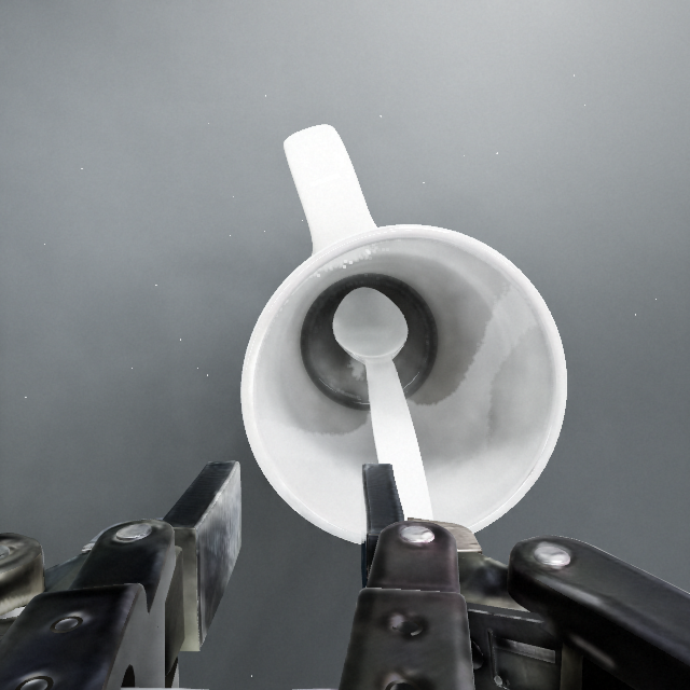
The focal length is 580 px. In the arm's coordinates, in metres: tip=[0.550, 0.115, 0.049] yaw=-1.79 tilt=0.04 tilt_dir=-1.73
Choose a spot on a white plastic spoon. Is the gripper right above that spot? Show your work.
White plastic spoon: pixel (360, 335)
Spot straight below the gripper: (307, 422)
Offset right in the picture ≈ 0.022 m
Offset up in the picture ≈ 0.027 m
Picture right, in the arm's axes = (cos(yaw), sin(yaw)) = (cos(-1.79), sin(-1.79)) = (-0.217, -0.976)
Picture up, in the arm's axes = (-sin(yaw), cos(yaw)) = (0.976, -0.217)
Move = offset right * picture right + offset up * picture up = 0.022 * (-0.217, -0.976) + 0.027 * (0.976, -0.217) = (0.022, -0.027) m
Goal = tip + move = (0.550, 0.115) + (0.022, -0.027) = (0.572, 0.088) m
Length of the move = sqrt(0.022^2 + (-0.027)^2) = 0.035 m
Lined up (within 0.02 m)? 0.035 >= 0.02, so no
